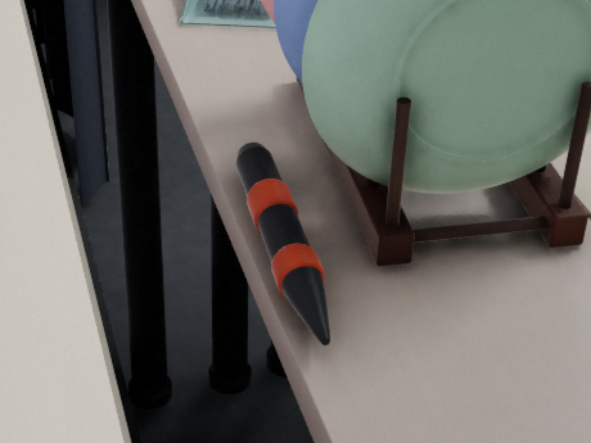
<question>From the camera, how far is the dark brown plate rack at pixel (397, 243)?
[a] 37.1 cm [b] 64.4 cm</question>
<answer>[b]</answer>
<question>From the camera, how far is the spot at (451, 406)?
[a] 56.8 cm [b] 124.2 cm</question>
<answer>[a]</answer>
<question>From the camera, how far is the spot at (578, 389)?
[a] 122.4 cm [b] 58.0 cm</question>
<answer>[b]</answer>
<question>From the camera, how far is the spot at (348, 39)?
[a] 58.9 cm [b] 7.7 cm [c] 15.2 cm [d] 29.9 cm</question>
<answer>[a]</answer>
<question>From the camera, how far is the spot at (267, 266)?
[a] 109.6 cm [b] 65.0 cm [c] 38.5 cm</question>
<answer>[b]</answer>
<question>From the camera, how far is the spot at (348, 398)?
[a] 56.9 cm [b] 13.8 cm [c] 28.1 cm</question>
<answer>[a]</answer>
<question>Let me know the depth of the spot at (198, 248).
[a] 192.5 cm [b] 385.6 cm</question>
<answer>[a]</answer>
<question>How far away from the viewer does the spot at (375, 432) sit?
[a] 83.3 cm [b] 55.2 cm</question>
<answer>[b]</answer>
